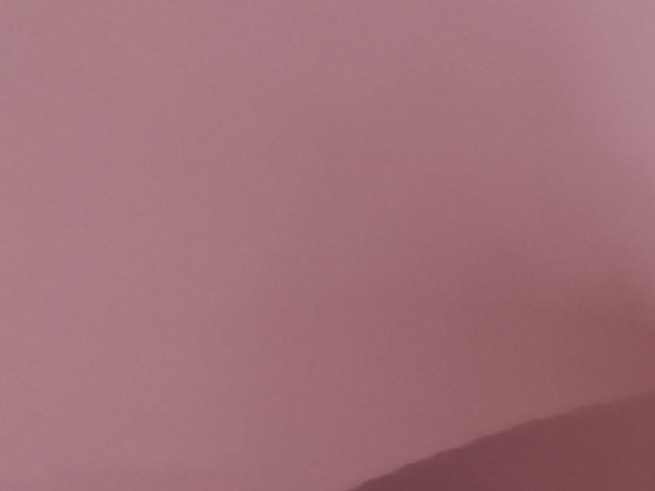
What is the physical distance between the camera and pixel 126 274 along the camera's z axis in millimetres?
70

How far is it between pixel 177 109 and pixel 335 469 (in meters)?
0.016

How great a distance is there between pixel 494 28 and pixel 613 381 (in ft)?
0.049

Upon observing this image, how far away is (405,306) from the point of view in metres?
0.070

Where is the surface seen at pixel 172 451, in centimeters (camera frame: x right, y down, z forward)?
(-0.7, 0.9, 7.1)

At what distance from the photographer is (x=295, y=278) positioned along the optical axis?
70 millimetres

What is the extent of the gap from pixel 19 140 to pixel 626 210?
0.081ft

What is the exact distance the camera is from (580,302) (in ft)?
0.225

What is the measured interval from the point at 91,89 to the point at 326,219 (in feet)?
0.036

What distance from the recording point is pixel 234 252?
7.0 centimetres

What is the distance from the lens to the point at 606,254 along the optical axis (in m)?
0.068

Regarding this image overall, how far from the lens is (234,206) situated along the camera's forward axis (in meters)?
0.070

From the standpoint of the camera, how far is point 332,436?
0.232 feet

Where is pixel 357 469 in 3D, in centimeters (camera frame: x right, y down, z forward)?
(0.1, 0.9, 7.1)

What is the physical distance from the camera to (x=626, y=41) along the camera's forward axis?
2.69 inches

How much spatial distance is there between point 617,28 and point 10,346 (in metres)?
0.028

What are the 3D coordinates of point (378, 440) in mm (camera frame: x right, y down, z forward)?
(2, 8, 71)
